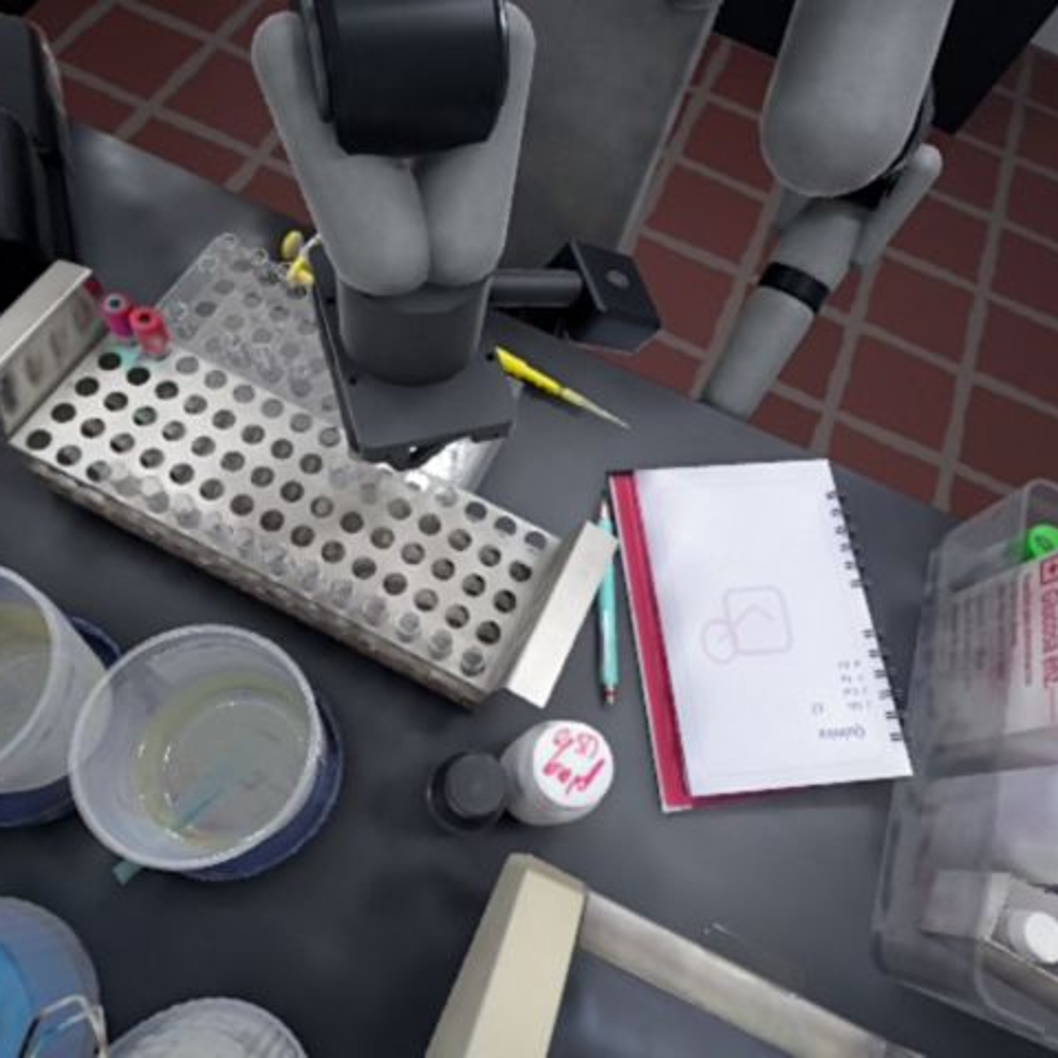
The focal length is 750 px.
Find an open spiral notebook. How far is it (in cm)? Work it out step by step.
Position in the image: (741, 560)
Edges: (736, 465), (789, 791)
Size in the image = √((789 - 736)² + (791 - 465)²) = 330 px
Actual size ≈ 20.5 cm
Distance = focal length × actual size / size in the image = 750 × 20.5 / 330 = 46.6 cm
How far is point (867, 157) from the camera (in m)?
0.414
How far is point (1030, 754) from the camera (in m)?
0.418
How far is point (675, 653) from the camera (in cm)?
44.8
